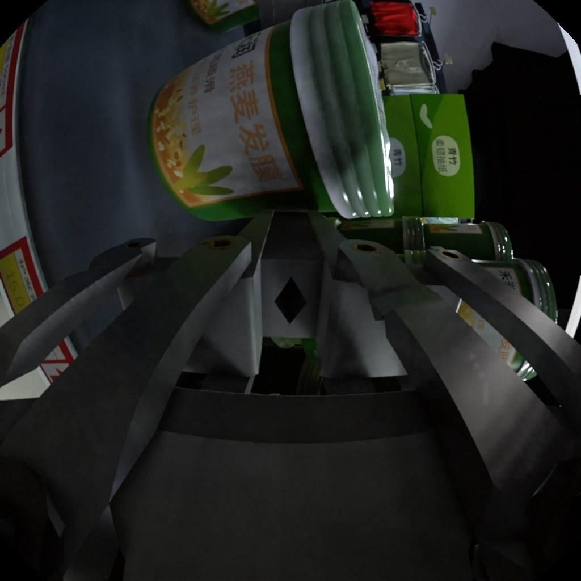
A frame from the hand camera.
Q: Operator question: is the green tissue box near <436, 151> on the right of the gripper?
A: Yes
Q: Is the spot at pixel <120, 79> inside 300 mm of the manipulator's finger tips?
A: Yes
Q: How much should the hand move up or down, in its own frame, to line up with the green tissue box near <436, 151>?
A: 66 mm up
